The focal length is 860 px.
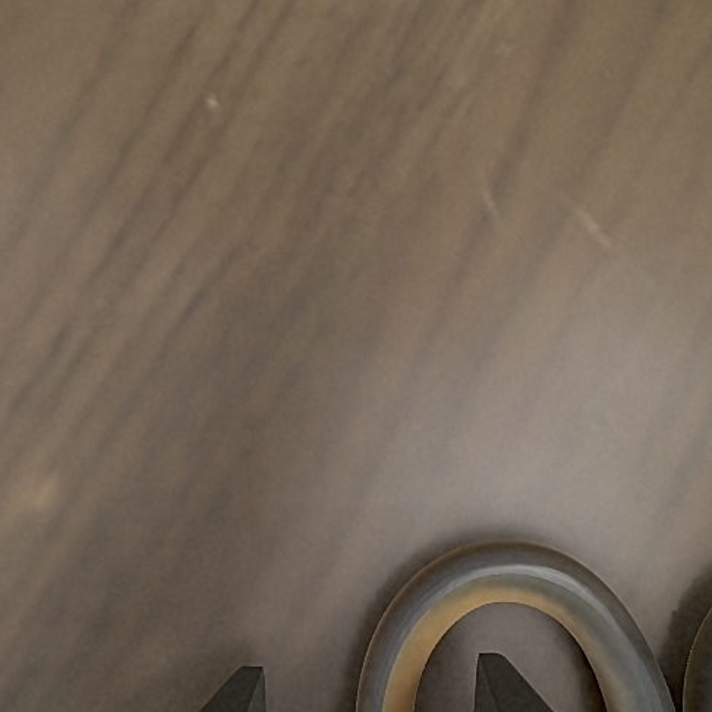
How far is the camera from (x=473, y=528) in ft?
0.40

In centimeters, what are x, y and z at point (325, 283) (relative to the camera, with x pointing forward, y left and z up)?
(12.7, 0.4, 1.1)

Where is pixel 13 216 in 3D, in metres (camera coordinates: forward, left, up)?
(0.129, 0.052, 0.021)

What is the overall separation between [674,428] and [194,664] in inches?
2.98

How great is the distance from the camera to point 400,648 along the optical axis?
10.8 cm

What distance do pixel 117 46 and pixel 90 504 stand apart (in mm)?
70

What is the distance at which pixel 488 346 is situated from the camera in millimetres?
125

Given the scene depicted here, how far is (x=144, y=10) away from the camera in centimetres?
13.3

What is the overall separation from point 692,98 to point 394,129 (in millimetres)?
44

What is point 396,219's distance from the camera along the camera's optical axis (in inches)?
5.03

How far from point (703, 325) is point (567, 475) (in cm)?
2.9

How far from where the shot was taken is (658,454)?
12.3 cm

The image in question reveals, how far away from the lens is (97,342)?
0.415ft

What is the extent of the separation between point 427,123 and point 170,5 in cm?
4.4

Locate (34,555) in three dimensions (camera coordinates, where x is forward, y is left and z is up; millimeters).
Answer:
(123, 46, -29)

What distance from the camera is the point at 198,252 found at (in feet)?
0.42

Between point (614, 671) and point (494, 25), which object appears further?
point (494, 25)

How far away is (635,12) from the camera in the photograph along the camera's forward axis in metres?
0.13

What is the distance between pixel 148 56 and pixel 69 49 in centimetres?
1.3

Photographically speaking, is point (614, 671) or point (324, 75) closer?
point (614, 671)
